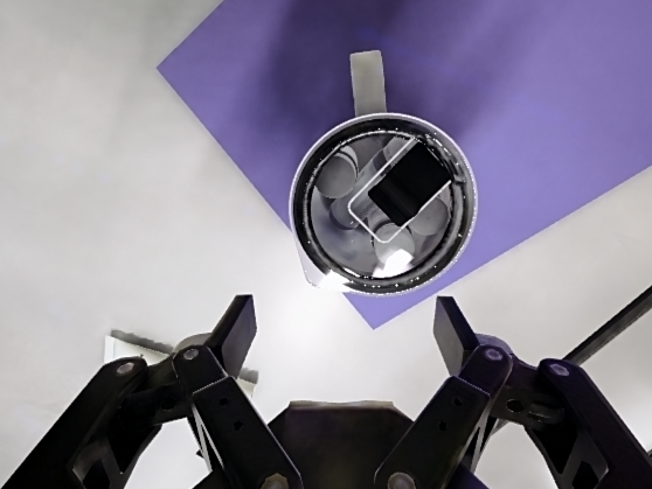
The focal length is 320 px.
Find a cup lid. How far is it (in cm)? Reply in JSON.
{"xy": [366, 187], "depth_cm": 15.0}
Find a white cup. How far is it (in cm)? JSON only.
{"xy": [361, 79], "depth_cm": 14.1}
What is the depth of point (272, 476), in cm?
6.5
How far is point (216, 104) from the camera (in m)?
0.223
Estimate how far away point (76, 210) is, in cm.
25.5
